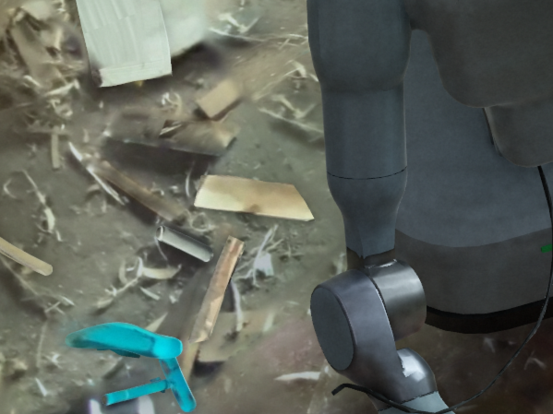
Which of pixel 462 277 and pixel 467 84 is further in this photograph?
pixel 462 277

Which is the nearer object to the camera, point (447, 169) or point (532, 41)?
point (532, 41)

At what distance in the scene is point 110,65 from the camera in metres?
2.86

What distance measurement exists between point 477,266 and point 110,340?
0.58 m

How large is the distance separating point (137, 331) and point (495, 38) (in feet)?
2.95

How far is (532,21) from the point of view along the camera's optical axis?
1812 mm

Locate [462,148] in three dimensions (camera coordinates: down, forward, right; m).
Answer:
(-0.075, 2.301, 0.241)

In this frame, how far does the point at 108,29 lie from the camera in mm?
2907

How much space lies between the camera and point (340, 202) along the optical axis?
1.92 meters

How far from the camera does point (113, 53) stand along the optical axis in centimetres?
287.5

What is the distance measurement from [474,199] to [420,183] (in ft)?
0.25

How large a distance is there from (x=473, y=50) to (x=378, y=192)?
7.25 inches

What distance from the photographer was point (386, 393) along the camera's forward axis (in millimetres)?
1930

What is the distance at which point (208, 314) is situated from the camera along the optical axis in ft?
8.41

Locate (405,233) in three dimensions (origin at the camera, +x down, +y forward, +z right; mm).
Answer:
(34, 2280, 166)

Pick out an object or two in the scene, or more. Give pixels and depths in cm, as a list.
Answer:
- long beige rod (14, 254): 269.3 cm
- cyan jointed bars (108, 334): 254.8 cm
- short grey pipe (173, 234): 264.0 cm
- wood offcut (241, 196): 266.0 cm
- whitish notched block (108, 26): 291.2 cm

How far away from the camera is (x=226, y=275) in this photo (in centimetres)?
259.2

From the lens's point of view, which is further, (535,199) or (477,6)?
(535,199)
